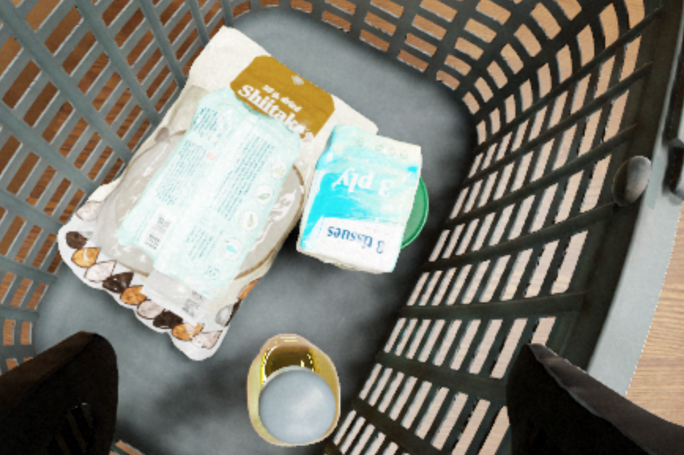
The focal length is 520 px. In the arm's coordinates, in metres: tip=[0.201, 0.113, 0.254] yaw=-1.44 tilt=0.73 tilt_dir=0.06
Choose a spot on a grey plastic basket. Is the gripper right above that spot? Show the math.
Grey plastic basket: pixel (175, 414)
Where the gripper would land: (289, 348)
Offset right in the picture ≈ -0.079 m
Offset up in the picture ≈ -0.056 m
Picture right, in the arm's axes = (cos(yaw), sin(yaw)) = (cos(-1.44), sin(-1.44)) = (0.130, -0.991)
Picture up, in the arm's axes = (-sin(yaw), cos(yaw)) = (0.991, 0.130)
Move = offset right · picture right + offset up · picture up = -0.079 · (0.130, -0.991) + (-0.056) · (0.991, 0.130) = (-0.066, 0.071) m
Goal = tip + move = (0.201, 0.113) + (-0.066, 0.071) = (0.135, 0.184) m
Length of the move = √((-0.066)² + 0.071²) = 0.097 m
Lined up (within 0.02 m)? 0.097 ≥ 0.02, so no
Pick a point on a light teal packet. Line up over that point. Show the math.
Light teal packet: pixel (216, 177)
Where the gripper would land: (289, 348)
Offset right in the picture ≈ -0.048 m
Offset up in the picture ≈ 0.106 m
Picture right, in the arm's axes = (cos(yaw), sin(yaw)) = (cos(-1.44), sin(-1.44)) = (0.130, -0.991)
Picture up, in the arm's axes = (-sin(yaw), cos(yaw)) = (0.991, 0.130)
Move = offset right · picture right + offset up · picture up = -0.048 · (0.130, -0.991) + 0.106 · (0.991, 0.130) = (0.099, 0.061) m
Goal = tip + move = (0.201, 0.113) + (0.099, 0.061) = (0.300, 0.174) m
Length of the move = √(0.099² + 0.061²) = 0.116 m
Already lined up (within 0.02 m)? 0.116 ≥ 0.02, so no
